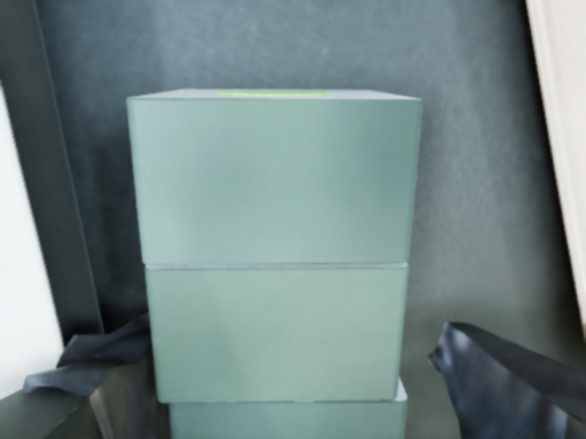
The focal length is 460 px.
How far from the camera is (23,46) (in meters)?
0.07

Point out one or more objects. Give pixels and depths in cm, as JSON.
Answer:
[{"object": "green block", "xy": [210, 336], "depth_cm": 6.5}]

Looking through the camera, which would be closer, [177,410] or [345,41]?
[177,410]

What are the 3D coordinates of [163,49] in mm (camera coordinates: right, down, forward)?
(-25, -33, 88)

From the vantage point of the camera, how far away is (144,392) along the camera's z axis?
0.231 ft

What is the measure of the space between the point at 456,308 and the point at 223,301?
6.5 centimetres

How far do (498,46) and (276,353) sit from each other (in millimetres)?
72

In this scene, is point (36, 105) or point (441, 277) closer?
point (36, 105)

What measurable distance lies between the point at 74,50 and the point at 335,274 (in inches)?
2.63

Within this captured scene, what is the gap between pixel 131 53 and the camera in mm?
88

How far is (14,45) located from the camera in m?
0.07

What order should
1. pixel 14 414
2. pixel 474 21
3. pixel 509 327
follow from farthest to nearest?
pixel 509 327 > pixel 474 21 > pixel 14 414

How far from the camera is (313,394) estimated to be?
69mm

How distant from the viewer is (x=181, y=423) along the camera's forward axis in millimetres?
69

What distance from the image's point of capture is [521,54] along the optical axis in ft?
0.30

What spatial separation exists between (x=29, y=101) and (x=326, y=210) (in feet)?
0.15

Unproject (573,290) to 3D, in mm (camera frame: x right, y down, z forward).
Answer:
(65, 17, 107)

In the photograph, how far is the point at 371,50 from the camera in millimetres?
90
